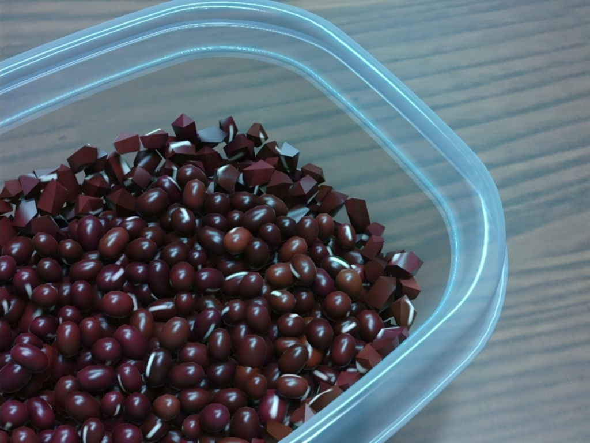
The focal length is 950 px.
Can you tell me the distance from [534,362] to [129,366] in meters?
0.121

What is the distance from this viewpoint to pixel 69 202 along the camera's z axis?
0.239 m

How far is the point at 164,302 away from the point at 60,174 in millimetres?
43

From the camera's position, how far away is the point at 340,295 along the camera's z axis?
0.733ft

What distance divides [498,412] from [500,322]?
0.095 feet

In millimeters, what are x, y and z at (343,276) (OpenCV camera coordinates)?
(12, 13, 228)

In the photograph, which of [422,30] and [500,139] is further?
[422,30]

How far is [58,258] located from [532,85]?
0.612 ft

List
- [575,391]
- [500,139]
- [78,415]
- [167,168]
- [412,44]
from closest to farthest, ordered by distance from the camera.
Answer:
[78,415] → [167,168] → [575,391] → [500,139] → [412,44]

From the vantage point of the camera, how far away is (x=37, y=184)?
0.756ft

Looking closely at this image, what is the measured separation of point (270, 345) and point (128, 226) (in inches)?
1.79

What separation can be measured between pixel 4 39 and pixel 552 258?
19.7 cm

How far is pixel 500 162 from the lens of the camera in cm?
31.5

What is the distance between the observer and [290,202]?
24.9cm

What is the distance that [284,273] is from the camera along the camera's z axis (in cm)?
22.6

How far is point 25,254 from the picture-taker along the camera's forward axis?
22.9 cm

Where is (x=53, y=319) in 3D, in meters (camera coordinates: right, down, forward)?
(-0.056, 0.023, 0.220)

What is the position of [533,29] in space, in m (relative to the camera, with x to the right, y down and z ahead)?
(0.089, -0.071, 0.355)

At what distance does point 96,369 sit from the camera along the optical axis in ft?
0.697

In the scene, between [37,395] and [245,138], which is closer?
[37,395]

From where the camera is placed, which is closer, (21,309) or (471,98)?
(21,309)

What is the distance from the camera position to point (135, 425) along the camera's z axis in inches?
8.48

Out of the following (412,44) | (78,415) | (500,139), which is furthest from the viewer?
(412,44)
